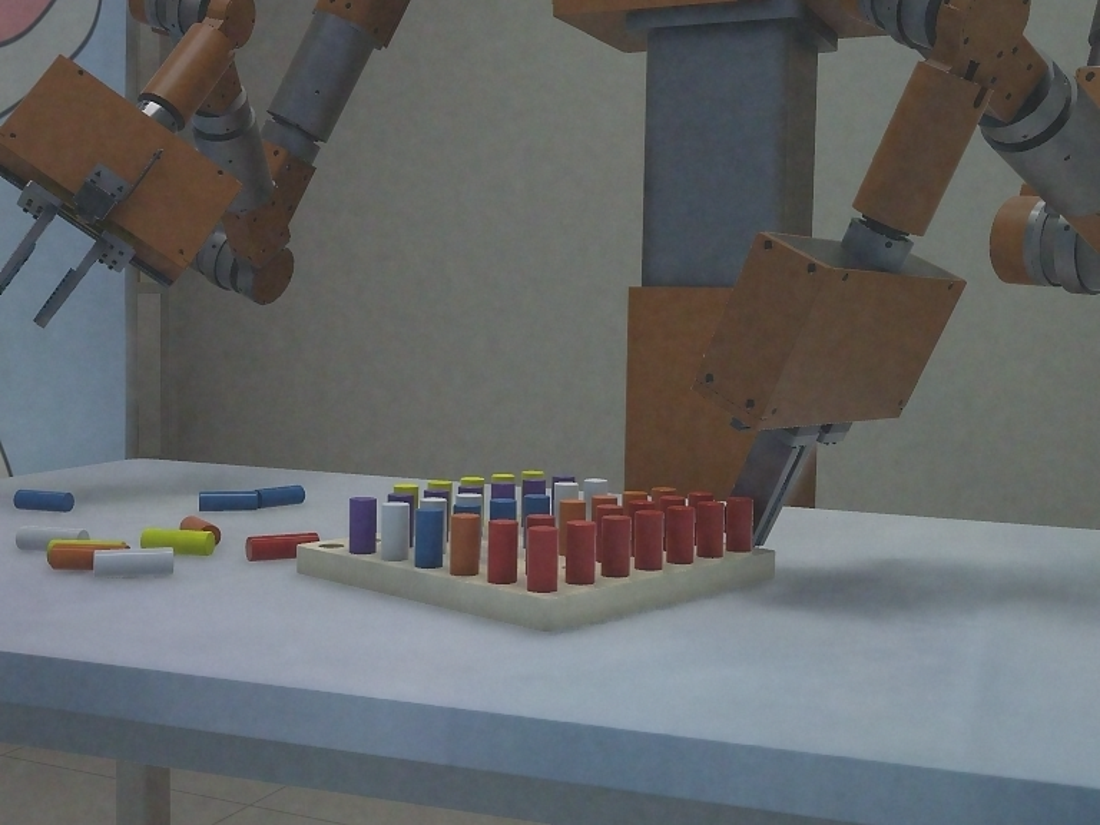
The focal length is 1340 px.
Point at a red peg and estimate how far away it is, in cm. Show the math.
Pixel: (610, 540)
Endpoints: (614, 578), (616, 515)
Size in the image = sqrt((616 - 614)^2 + (578 - 515)^2) = 63 px
True size ≈ 3.1 cm
Distance = focal length * true size / size in the image = 1340 * 3.1 / 63 = 65.9 cm
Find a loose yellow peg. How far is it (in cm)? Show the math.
Pixel: (175, 537)
Endpoints: (140, 540), (214, 543)
Size in the image = sqrt((214 - 140)^2 + (543 - 540)^2) = 74 px
True size ≈ 4.3 cm
Distance = focal length * true size / size in the image = 1340 * 4.3 / 74 = 77.9 cm
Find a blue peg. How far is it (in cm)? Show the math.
Pixel: (46, 502)
Endpoints: (12, 498), (74, 502)
Size in the image = sqrt((74 - 12)^2 + (502 - 498)^2) = 62 px
True size ≈ 4.4 cm
Distance = focal length * true size / size in the image = 1340 * 4.4 / 62 = 95.1 cm
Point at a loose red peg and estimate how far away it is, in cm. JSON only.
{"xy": [258, 552], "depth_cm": 75.8}
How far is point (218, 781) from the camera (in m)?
2.520
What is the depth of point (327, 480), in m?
1.138
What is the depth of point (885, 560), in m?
0.800
